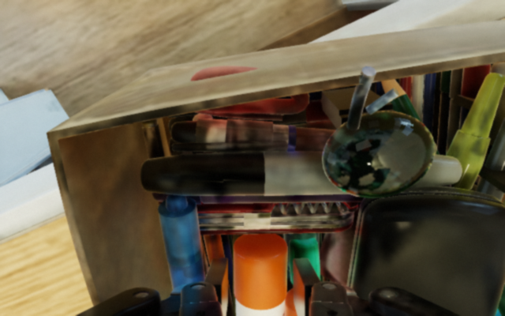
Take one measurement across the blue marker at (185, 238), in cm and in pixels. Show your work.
Actual size ≈ 1.6 cm
Endpoints: (163, 243), (200, 236)
Size in the image = √((200 − 163)² + (243 − 236)²) = 38 px
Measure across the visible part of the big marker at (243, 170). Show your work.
Actual size ≈ 1.7 cm
Endpoints: (243, 152), (244, 194)
Size in the image = √((244 − 243)² + (194 − 152)²) = 42 px
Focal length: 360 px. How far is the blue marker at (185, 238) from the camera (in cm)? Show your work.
Distance from the camera = focal length × actual size ÷ size in the image = 360 × 1.6 ÷ 38 = 15.2 cm
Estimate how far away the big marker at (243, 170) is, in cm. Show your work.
Distance from the camera = focal length × actual size ÷ size in the image = 360 × 1.7 ÷ 42 = 14.6 cm
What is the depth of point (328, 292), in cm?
12.1
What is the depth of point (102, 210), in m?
0.13
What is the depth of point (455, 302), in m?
0.15
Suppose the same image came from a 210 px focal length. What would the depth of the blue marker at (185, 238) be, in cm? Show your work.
Distance from the camera = focal length × actual size ÷ size in the image = 210 × 1.6 ÷ 38 = 8.8 cm
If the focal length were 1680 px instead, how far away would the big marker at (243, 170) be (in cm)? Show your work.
Distance from the camera = focal length × actual size ÷ size in the image = 1680 × 1.7 ÷ 42 = 68.0 cm
